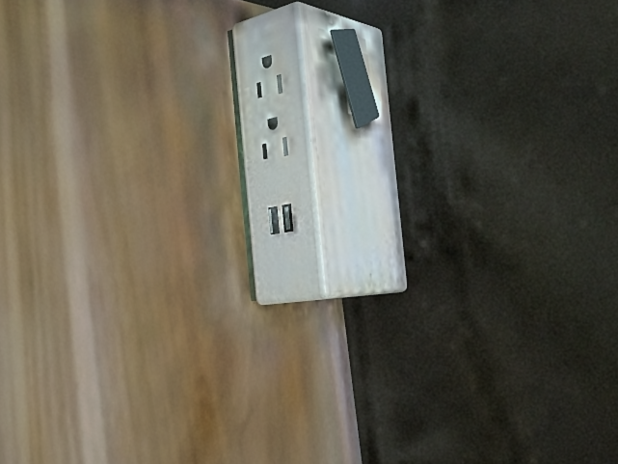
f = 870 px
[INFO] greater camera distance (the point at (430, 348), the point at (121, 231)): The point at (430, 348).
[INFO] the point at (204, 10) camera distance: 16.7 inches.
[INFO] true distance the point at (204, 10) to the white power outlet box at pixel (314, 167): 3.8 inches.
